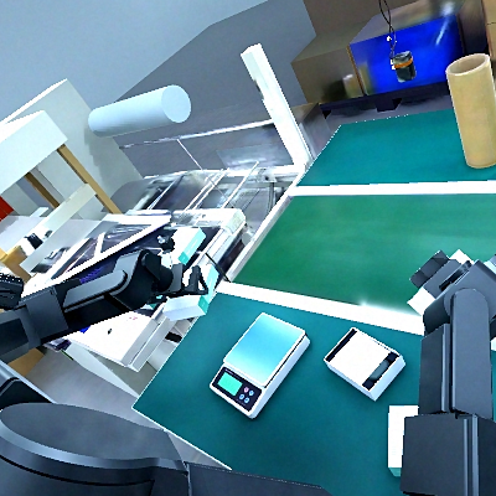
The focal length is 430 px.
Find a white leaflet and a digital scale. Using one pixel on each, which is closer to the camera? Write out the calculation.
White leaflet: pixel (358, 354), depth ≈ 84.0 cm
Digital scale: pixel (259, 346), depth ≈ 95.9 cm
Compare the depths: 84.0 < 95.9
Closer to the camera: white leaflet
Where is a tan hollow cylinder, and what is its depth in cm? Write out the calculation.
Position in the image: (469, 106)
Edges: (466, 57), (488, 167)
Apparent size = √((488 − 466)² + (167 − 57)²) = 112 px
True size ≈ 27.2 cm
Distance = focal length × true size / apparent size = 430 × 27.2 / 112 = 104.4 cm
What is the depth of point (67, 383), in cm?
258.2
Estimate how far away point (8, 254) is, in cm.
152.5
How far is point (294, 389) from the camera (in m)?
0.883
